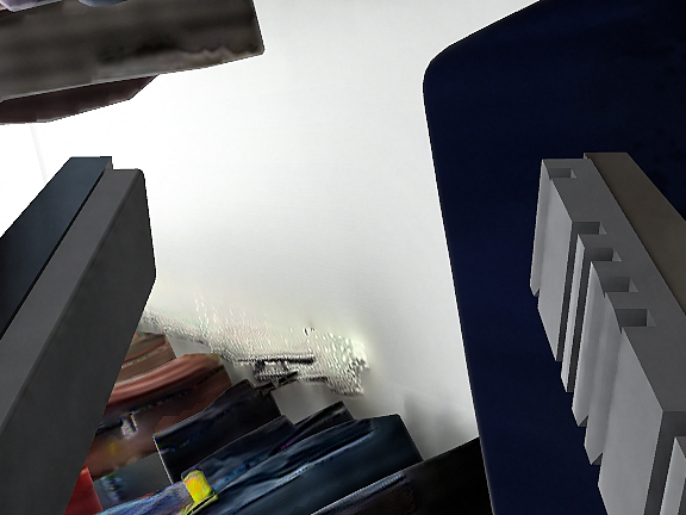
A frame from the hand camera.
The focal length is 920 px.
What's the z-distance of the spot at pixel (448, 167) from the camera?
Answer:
12.8 inches
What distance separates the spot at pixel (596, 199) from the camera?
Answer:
2.7 inches
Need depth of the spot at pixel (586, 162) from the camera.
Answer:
3.0 inches
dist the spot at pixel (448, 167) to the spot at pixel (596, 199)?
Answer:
10.1 inches
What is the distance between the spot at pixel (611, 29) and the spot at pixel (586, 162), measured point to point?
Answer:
8.3 inches
